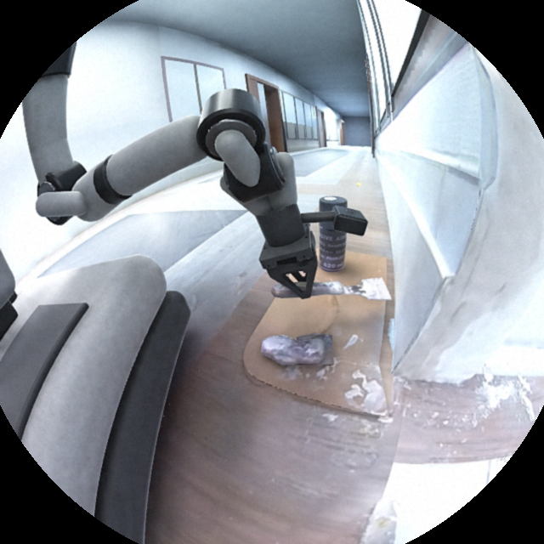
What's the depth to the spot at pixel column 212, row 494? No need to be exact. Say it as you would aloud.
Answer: Six inches
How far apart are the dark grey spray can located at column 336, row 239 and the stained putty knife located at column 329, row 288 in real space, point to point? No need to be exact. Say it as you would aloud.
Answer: Six inches
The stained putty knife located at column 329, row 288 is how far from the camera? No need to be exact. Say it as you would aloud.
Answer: Thirteen inches
